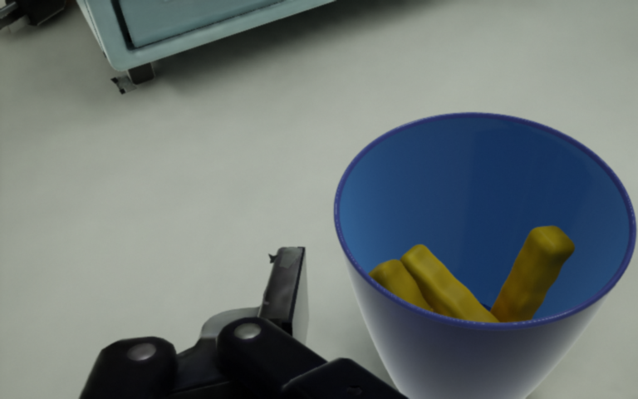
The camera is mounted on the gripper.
### What distance separates the yellow fry at x=538, y=249 from the camera, in mm? Tell me briefly.
Approximately 189 mm.

### Where along the depth axis is the spot at x=416, y=272, counting from the camera, in mm? Tell me briefly.
Around 201 mm.

### Check which of the spot at x=463, y=110 and the spot at x=418, y=383 is farther from the camera. Tell me briefly.
Looks like the spot at x=463, y=110.

